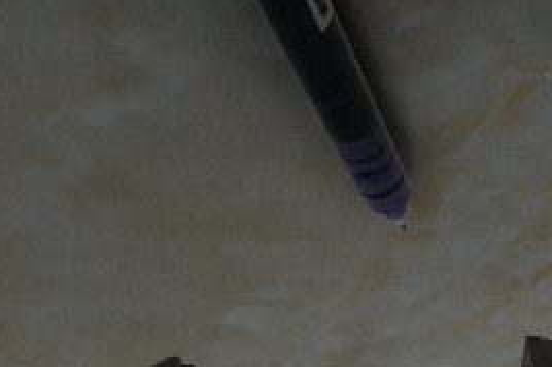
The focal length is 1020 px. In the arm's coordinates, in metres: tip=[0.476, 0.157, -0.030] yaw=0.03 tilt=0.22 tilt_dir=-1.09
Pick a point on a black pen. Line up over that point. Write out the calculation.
Black pen: at (326, 60)
Spot straight below the gripper: (324, 99)
Error right in the picture ≈ 0.001 m
Error up in the picture ≈ 0.009 m
Picture right, in the arm's axes = (cos(yaw), sin(yaw)) = (cos(0.03), sin(0.03)) = (1.000, 0.030)
Picture up, in the arm's axes = (-sin(yaw), cos(yaw)) = (-0.030, 1.000)
Move = error right * picture right + error up * picture up = 0.001 * (1.000, 0.030) + 0.009 * (-0.030, 1.000) = (0.001, 0.009) m
Target = tip + move = (0.476, 0.157) + (0.001, 0.009) = (0.477, 0.166) m
Length of the move = sqrt(0.001^2 + 0.009^2) = 0.009 m
Lined up already (within 0.02 m)? 0.009 < 0.02, so yes
